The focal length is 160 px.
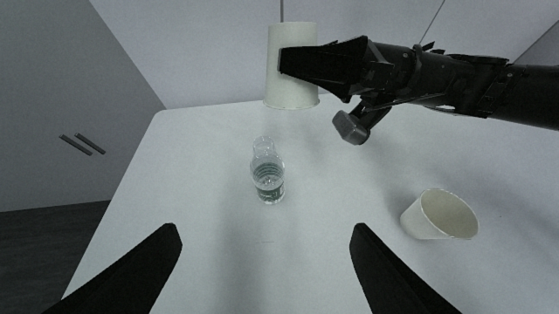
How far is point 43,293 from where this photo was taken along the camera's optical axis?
859 mm

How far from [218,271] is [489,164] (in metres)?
0.63

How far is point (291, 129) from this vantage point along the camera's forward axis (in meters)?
0.47

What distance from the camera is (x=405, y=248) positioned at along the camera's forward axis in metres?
0.29

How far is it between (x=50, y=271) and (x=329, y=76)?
66.96 inches

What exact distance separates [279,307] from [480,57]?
0.41m

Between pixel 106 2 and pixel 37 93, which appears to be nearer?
pixel 106 2

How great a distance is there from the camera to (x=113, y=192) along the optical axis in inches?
42.47

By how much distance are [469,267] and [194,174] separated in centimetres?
55.4

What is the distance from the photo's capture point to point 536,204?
327mm

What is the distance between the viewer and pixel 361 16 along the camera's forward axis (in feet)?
1.38

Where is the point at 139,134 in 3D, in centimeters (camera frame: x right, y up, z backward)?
(-61.4, 9.8, -71.3)

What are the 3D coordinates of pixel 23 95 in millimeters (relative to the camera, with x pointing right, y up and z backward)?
(-837, 201, -531)

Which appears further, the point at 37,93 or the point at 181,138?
the point at 37,93

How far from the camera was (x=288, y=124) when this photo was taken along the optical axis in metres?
0.48

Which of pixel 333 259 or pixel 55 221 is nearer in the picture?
pixel 333 259

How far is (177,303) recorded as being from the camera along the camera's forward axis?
0.26 meters

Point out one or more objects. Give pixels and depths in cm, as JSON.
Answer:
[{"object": "clear water bottle", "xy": [265, 153], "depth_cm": 22.1}, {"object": "white paper cup", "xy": [458, 223], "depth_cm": 26.0}]
